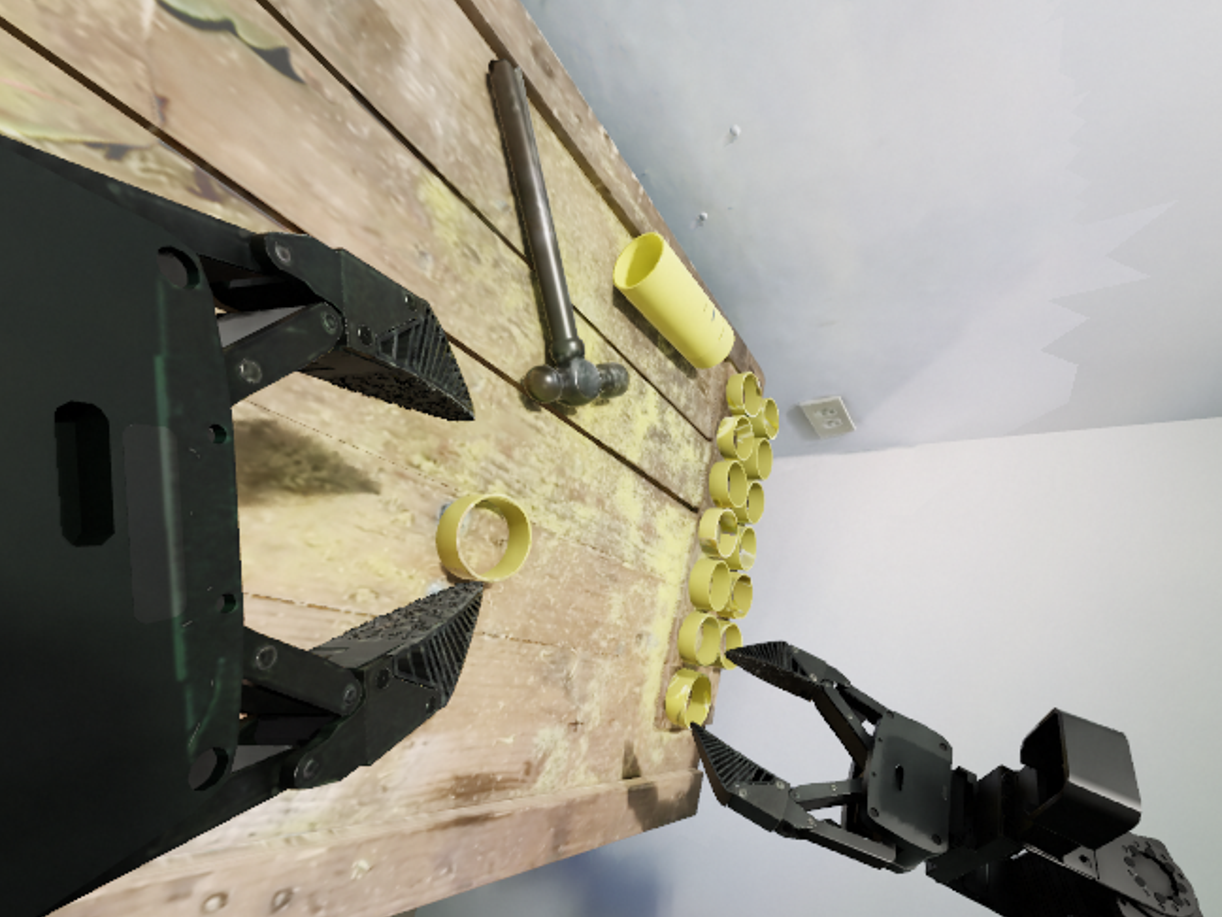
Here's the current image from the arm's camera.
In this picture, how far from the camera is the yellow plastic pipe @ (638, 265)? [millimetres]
The camera is 400 mm from the yellow plastic pipe @ (638, 265).
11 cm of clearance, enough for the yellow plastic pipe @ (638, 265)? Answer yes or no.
yes
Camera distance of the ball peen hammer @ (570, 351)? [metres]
0.317 m, roughly.
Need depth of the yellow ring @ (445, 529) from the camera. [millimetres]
Depth: 258 mm.
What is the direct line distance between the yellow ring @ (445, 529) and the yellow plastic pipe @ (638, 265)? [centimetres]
roughly 27.9 cm
